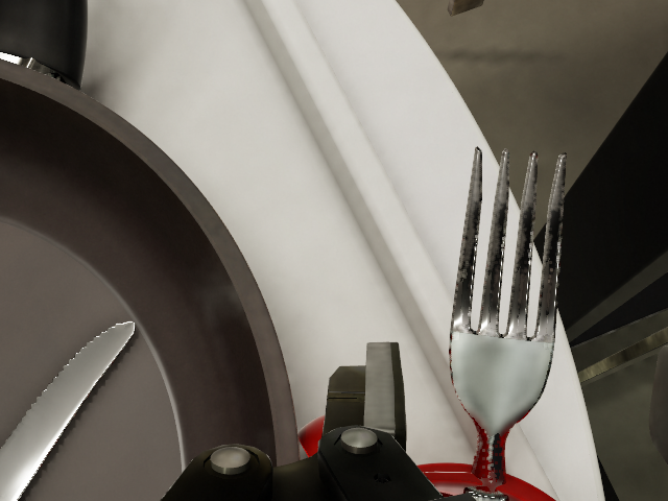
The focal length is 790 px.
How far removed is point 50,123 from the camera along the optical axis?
28.4 centimetres

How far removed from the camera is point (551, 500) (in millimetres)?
208

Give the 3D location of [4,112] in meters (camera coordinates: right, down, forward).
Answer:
(-0.120, -0.050, 0.289)

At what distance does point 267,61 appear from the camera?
0.336 m

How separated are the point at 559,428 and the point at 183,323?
145mm

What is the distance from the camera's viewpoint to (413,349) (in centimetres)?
29.8

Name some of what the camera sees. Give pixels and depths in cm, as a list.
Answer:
- fork (486,365): 19.0 cm

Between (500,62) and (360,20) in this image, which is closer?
(360,20)

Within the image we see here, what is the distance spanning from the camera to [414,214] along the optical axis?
32.1cm

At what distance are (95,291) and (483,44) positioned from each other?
981mm

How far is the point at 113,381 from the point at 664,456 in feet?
0.661

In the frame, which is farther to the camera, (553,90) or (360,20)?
(553,90)

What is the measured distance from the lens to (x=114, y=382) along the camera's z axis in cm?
29.3

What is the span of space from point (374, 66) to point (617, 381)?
2.640 feet

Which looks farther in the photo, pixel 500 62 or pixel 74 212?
pixel 500 62

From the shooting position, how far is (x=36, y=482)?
282 mm

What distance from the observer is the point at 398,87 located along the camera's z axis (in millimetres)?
339

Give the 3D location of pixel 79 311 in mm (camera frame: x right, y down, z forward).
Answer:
(-96, 23, 301)
